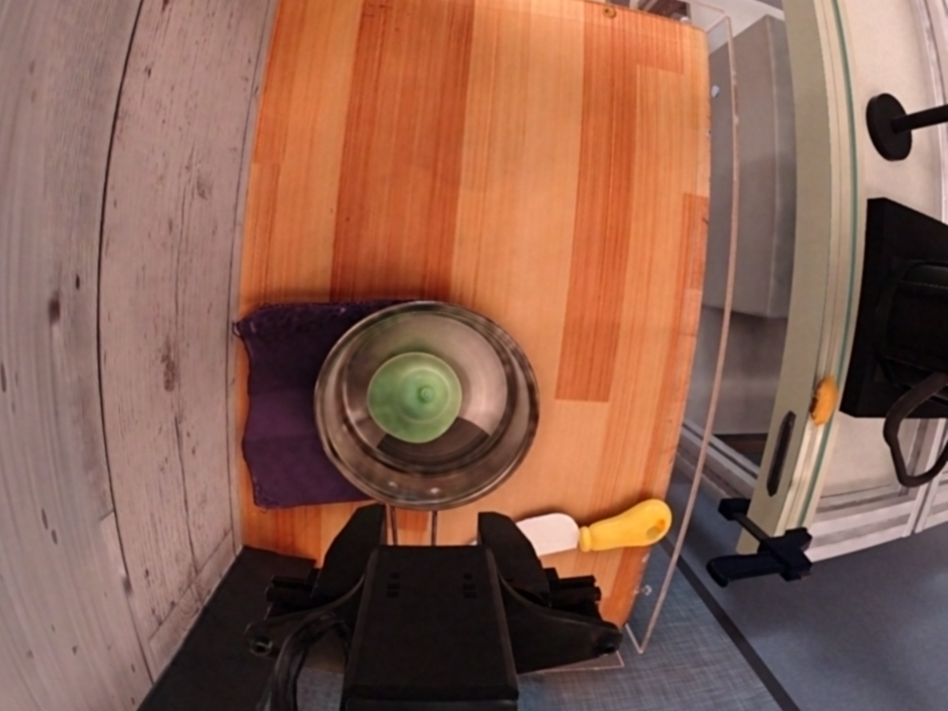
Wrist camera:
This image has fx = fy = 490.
Say whether the green pear is less than 3 cm from the pincer tips. Return JSON.
Answer:
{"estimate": false}
Which vertical adjustment, up or down in the camera picture, aims the jaws straight at the yellow handled toy knife? Return JSON.
Answer:
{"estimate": "down"}
Forward distance along the approach axis, fingertips to the yellow handled toy knife? (Unit: centimeters) Return JSON.
Answer:
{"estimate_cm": 7.6}
How far forward of the tool tip is the spot at pixel 506,416, along the tool axis? (Unit: centimeters) Return JSON.
Answer:
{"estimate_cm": 7.0}
What's the along-axis gap between the gripper tips and the spot at pixel 883,278? (Unit: centimeters) Return JSON.
Answer:
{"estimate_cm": 7.1}
